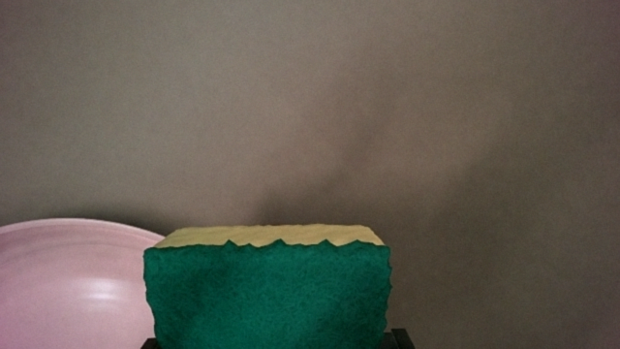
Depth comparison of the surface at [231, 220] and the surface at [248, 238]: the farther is the surface at [231, 220].
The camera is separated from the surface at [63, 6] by eight inches.
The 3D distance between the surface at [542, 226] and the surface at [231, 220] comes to six inches.
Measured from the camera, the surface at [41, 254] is eight inches away.
